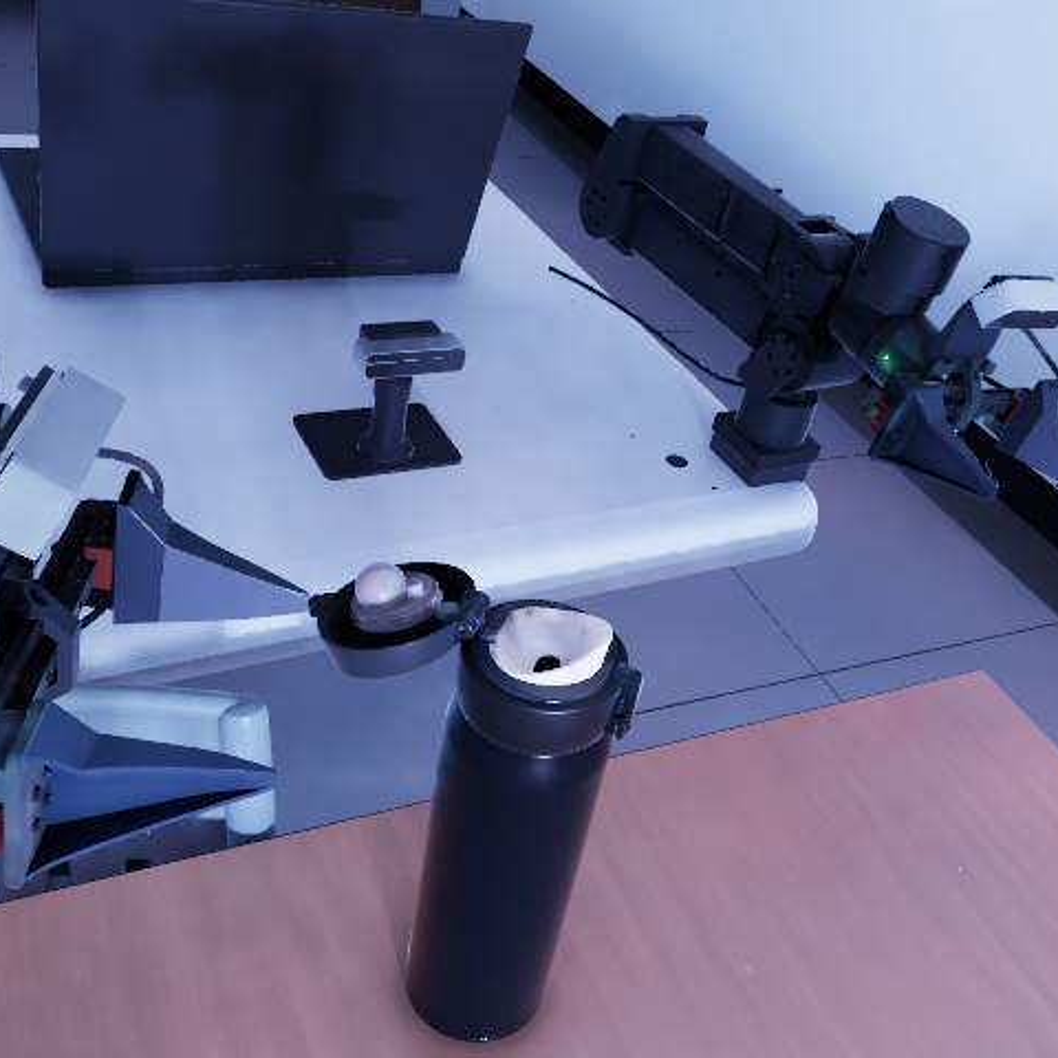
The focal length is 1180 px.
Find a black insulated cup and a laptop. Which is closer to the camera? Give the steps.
Black insulated cup: pixel (510, 706), depth: about 41.3 cm
Laptop: pixel (292, 186), depth: about 100.3 cm
Compare the depths: 41.3 < 100.3
Closer: black insulated cup
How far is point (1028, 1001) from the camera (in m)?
0.60
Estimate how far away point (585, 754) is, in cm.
43.6
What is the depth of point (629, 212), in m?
1.05
